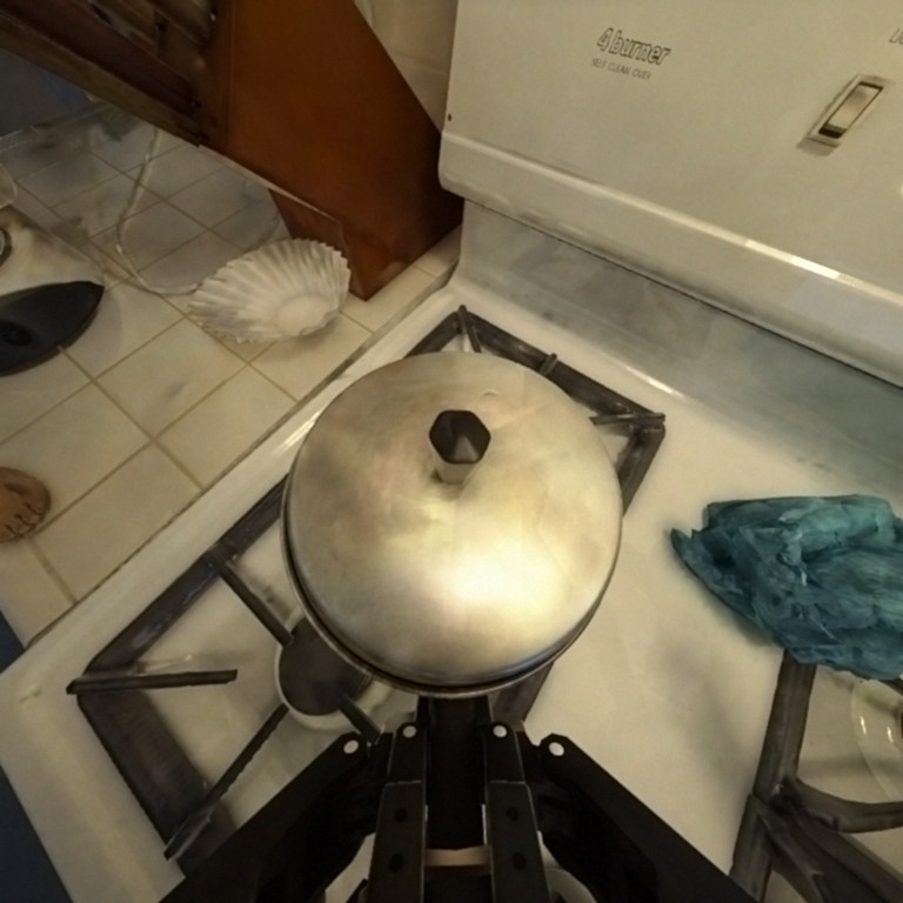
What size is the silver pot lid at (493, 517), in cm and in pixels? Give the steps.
True span ~ 14.3 cm
Opposite edges: (286, 517), (622, 517)
Span in the image = 622 - 286 = 336 px
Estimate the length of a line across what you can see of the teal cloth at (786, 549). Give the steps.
True span ~ 10.2 cm
Opposite edges: (786, 496), (786, 647)
Span in the image = 647 - 496 = 151 px
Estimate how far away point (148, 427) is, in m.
0.270
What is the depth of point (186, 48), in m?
0.164
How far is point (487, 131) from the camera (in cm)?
20.8
